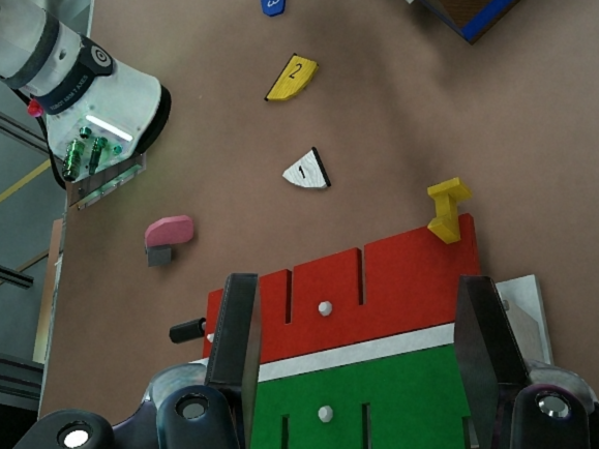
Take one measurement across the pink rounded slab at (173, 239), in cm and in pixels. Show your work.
Actual span ~ 6.1 cm
Endpoints: (144, 244), (192, 237)
Apparent span = sqrt((192 - 144)**2 + (244 - 237)**2) = 49 px
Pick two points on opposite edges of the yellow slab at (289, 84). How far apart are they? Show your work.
Actual span ~ 6.7 cm
Endpoints: (280, 100), (306, 59)
Apparent span = sqrt((306 - 280)**2 + (100 - 59)**2) = 49 px
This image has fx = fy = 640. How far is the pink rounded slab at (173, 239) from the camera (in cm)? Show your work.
Depth = focal length * actual span / apparent span = 640 * 6.1 / 49 = 79.7 cm
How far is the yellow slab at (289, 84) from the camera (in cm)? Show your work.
Depth = focal length * actual span / apparent span = 640 * 6.7 / 49 = 87.5 cm
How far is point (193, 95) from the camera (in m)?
1.004
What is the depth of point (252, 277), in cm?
14.4
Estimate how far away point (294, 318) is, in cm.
56.8
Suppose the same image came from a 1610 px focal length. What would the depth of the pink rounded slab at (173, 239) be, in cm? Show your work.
Depth = focal length * actual span / apparent span = 1610 * 6.1 / 49 = 200.4 cm
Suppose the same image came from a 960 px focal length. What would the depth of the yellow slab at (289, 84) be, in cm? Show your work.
Depth = focal length * actual span / apparent span = 960 * 6.7 / 49 = 131.3 cm
